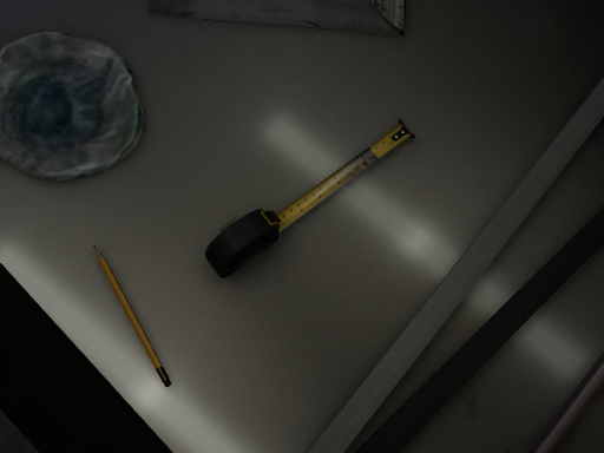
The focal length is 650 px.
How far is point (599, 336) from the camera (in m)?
0.676
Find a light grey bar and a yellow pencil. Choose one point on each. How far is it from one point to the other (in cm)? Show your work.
Light grey bar: at (380, 378), depth ≈ 63.5 cm
Yellow pencil: at (162, 374), depth ≈ 62.8 cm
Difference in the image plane ≈ 21.3 cm
Depth difference = 63.5 - 62.8 = 0.7 cm
Distance = √(difference in the image plane² + depth difference²) = √(21.3² + 0.7²) = 21.3 cm
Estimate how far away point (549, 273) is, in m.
0.677
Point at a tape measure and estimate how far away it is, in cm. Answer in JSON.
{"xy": [258, 225], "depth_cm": 61.9}
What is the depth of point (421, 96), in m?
0.742
